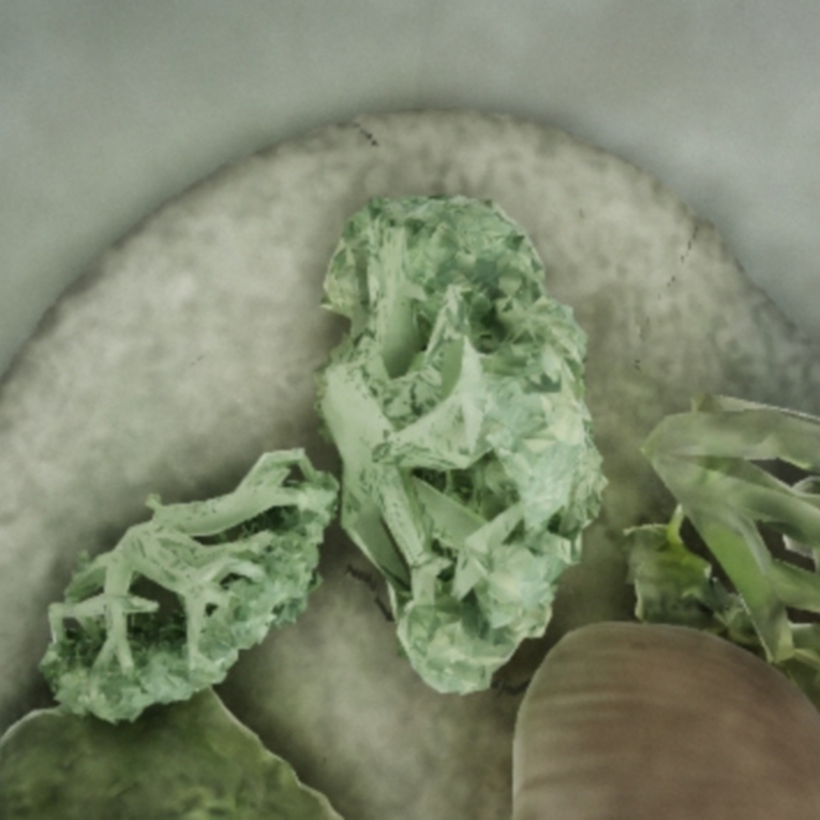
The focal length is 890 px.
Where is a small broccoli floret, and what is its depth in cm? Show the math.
Position in the image: (148, 654)
Edges: (53, 691), (332, 473)
Apparent size = sqrt((332 - 53)^2 + (691 - 473)^2) = 354 px
True size ≈ 4.4 cm
Distance from the camera = focal length * true size / apparent size = 890 * 4.4 / 354 = 11.1 cm
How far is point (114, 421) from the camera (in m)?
0.134
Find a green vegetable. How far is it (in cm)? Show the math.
Position in the image: (456, 359)
Edges: (425, 196), (492, 671)
Apparent size = sqrt((492 - 425)^2 + (671 - 196)^2) = 480 px
True size ≈ 6.2 cm
Distance from the camera = focal length * true size / apparent size = 890 * 6.2 / 480 = 11.5 cm
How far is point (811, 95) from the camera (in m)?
0.131
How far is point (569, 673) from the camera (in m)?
0.114
